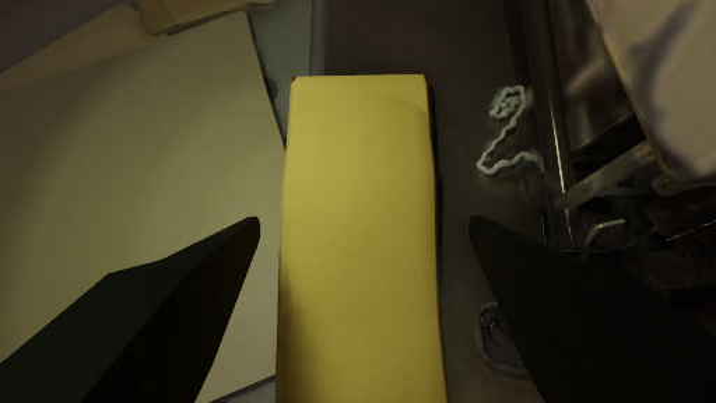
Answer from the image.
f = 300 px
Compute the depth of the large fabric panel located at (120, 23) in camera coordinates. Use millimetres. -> 224 mm
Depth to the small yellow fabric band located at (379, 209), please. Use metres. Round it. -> 0.08 m
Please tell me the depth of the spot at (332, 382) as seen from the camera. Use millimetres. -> 77 mm
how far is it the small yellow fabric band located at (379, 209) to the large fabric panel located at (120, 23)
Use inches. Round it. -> 11 in
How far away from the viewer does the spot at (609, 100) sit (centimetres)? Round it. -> 7 cm
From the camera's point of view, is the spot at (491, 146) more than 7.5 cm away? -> yes
